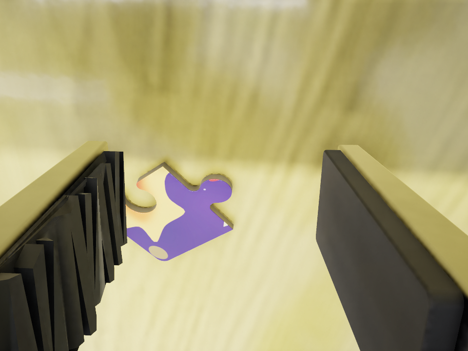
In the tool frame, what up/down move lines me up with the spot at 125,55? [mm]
up: 24 mm
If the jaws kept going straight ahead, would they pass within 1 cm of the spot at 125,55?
nope
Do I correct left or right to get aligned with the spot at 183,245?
left
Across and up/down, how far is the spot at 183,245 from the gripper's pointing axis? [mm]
left: 13 mm, down: 36 mm
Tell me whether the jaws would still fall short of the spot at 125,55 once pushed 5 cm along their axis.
nope
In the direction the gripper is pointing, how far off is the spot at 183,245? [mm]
~46 mm
